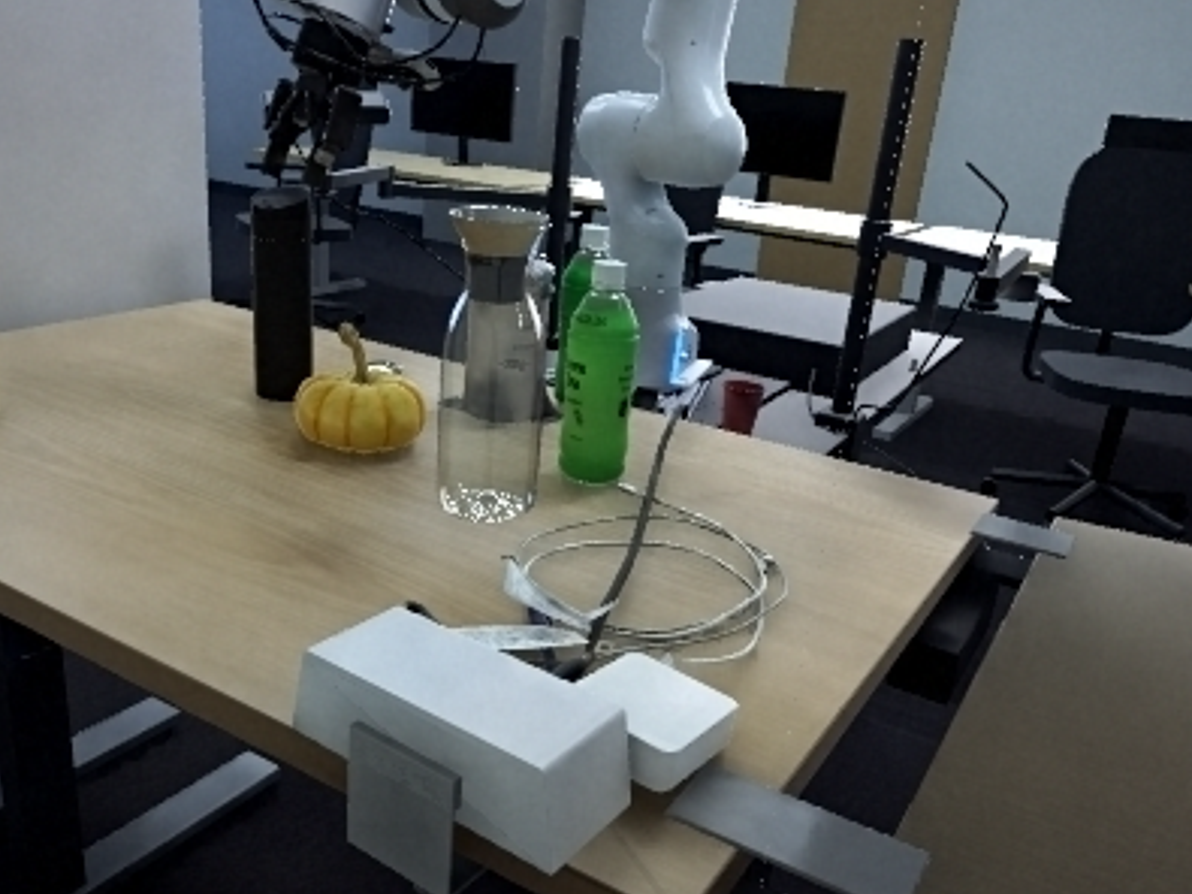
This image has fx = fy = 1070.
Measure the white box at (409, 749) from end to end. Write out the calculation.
Actual size ≈ 18.8 cm
Endpoints: (296, 699), (597, 834)
Size in the image = √((597 − 296)² + (834 − 699)²) = 330 px
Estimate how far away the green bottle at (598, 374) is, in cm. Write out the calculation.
Actual size ≈ 18.9 cm
Endpoints: (587, 485), (608, 284)
Size in the image = √((608 − 587)² + (485 − 284)²) = 202 px
Distance from the camera = focal length × actual size ÷ size in the image = 1070 × 18.9 ÷ 202 = 100.1 cm
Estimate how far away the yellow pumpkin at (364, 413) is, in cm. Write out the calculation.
Actual size ≈ 10.7 cm
Endpoints: (321, 374), (399, 446)
Size in the image = √((399 − 321)² + (446 − 374)²) = 106 px
Distance from the camera = focal length × actual size ÷ size in the image = 1070 × 10.7 ÷ 106 = 108.0 cm
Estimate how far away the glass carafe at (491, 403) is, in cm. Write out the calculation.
Actual size ≈ 24.1 cm
Endpoints: (489, 522), (495, 229)
Size in the image = √((495 − 489)² + (522 − 229)²) = 293 px
Distance from the camera = focal length × actual size ÷ size in the image = 1070 × 24.1 ÷ 293 = 88.0 cm
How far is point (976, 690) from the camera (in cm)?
72.6
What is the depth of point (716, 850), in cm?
55.2
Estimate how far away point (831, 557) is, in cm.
91.5
